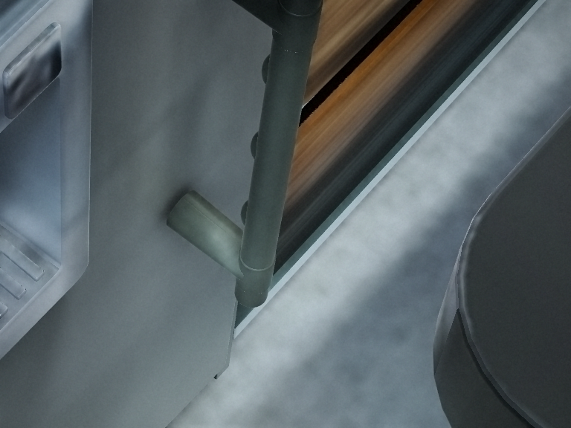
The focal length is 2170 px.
Q1. Distance from camera to point (183, 7): does it exceed 40 in? Answer yes or no.
A1. no

Q2. Figure out whether point (248, 238) or point (60, 41) is nearer the camera.
A2. point (60, 41)

Q3. Calculate the distance from point (124, 409) to point (60, 41). I need it in inches.
A3. 14.5

Q4. How far into the scene is point (97, 281), counting from the camera? I need it in inches.
A4. 30.4

